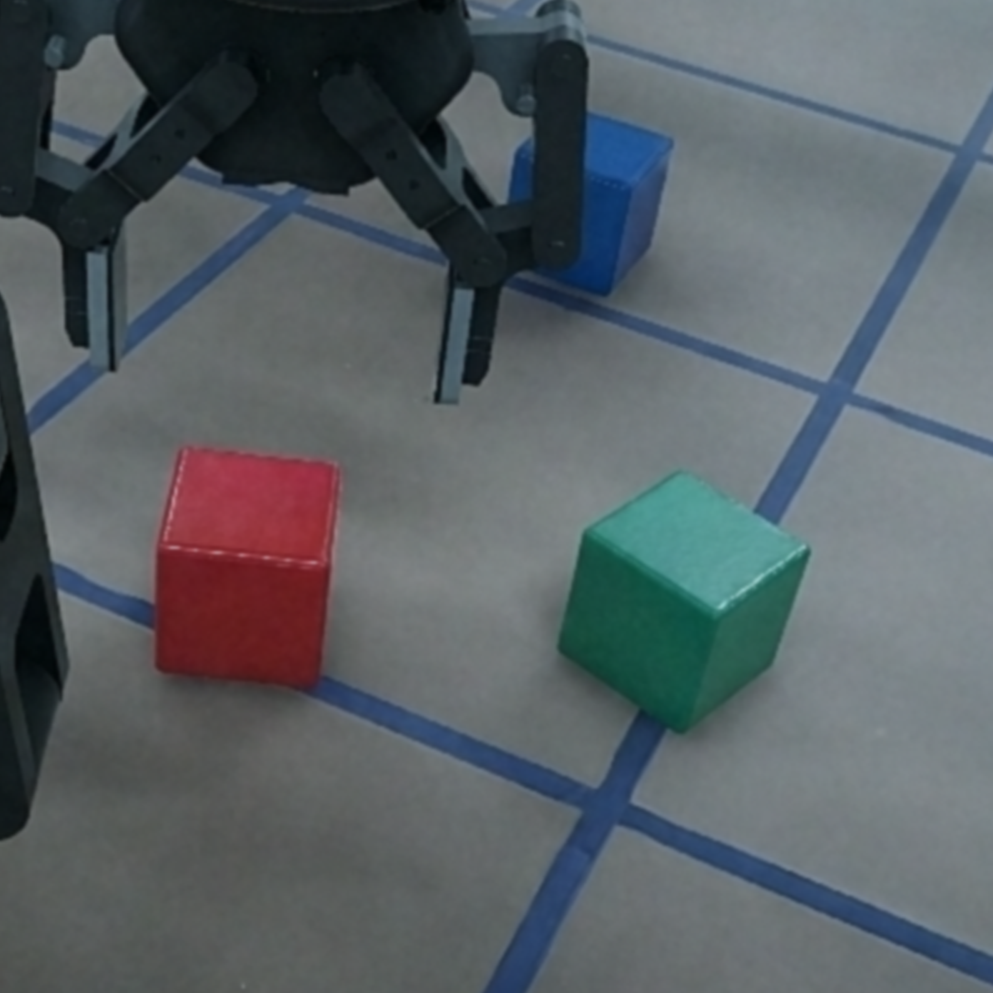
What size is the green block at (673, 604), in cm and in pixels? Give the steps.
Actual size ≈ 6.7 cm
Endpoints: (620, 693), (736, 501)
Size in pixels = √((736 − 620)² + (693 − 501)²) = 224 px
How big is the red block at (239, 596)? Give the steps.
Actual size ≈ 6.7 cm
Endpoints: (230, 681), (255, 454)
Size in pixels = √((255 − 230)² + (681 − 454)²) = 228 px
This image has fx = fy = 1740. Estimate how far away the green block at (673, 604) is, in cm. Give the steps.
Depth = focal length × actual size ÷ size in pixels = 1740 × 6.7 ÷ 224 = 52.0 cm
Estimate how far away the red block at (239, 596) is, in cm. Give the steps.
Depth = focal length × actual size ÷ size in pixels = 1740 × 6.7 ÷ 228 = 51.1 cm
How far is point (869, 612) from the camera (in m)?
0.568
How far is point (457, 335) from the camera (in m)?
0.450
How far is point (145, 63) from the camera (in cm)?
40.4
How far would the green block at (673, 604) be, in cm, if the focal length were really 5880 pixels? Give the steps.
Depth = focal length × actual size ÷ size in pixels = 5880 × 6.7 ÷ 224 = 175.9 cm
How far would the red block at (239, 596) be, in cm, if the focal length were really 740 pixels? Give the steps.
Depth = focal length × actual size ÷ size in pixels = 740 × 6.7 ÷ 228 = 21.7 cm
